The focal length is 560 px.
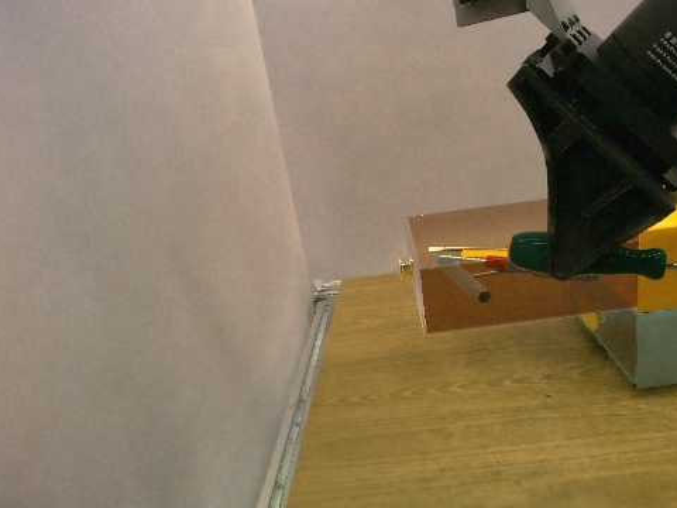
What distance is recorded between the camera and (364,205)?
834 millimetres

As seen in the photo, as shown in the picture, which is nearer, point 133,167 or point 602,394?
point 133,167

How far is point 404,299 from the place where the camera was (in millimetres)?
738

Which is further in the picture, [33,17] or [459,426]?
[459,426]

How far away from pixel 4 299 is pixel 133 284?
0.354 feet

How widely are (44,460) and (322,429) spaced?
0.28 meters

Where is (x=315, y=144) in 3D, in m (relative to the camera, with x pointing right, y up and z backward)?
(-0.032, 0.156, -0.810)

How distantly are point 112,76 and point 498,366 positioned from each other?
1.374 ft

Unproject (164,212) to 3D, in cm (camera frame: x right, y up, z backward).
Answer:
(-12.4, 3.0, -41.4)

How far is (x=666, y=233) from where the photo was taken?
42.7 cm

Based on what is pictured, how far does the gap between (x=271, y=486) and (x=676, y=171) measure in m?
0.38

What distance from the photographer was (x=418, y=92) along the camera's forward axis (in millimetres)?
773

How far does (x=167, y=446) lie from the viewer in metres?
0.38

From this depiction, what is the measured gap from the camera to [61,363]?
28.2 centimetres

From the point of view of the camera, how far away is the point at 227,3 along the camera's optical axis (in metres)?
0.64

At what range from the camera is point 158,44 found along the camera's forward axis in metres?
0.44

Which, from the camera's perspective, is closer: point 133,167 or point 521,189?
point 133,167
